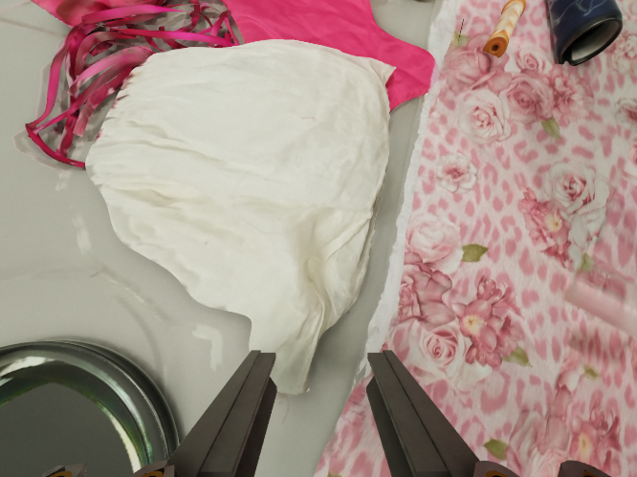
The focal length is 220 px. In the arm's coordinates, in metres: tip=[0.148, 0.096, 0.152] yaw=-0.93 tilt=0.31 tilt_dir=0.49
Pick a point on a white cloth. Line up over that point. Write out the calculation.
White cloth: at (208, 191)
Spot straight below the gripper: (317, 346)
Gap right in the image: about -0.075 m
Gap up in the image: about 0.108 m
Image right, in the arm's axes = (cos(yaw), sin(yaw)) = (cos(-0.93), sin(-0.93)) = (0.598, -0.802)
Image up, in the arm's axes = (-sin(yaw), cos(yaw)) = (0.802, 0.598)
Move = gap right * image right + gap up * image up = -0.075 * (0.598, -0.802) + 0.108 * (0.802, 0.598) = (0.042, 0.125) m
New position = tip + move = (0.148, 0.096) + (0.042, 0.125) = (0.190, 0.221) m
Length of the move = sqrt(0.042^2 + 0.125^2) = 0.132 m
Lined up already (within 0.02 m)? 0.132 >= 0.02, so no
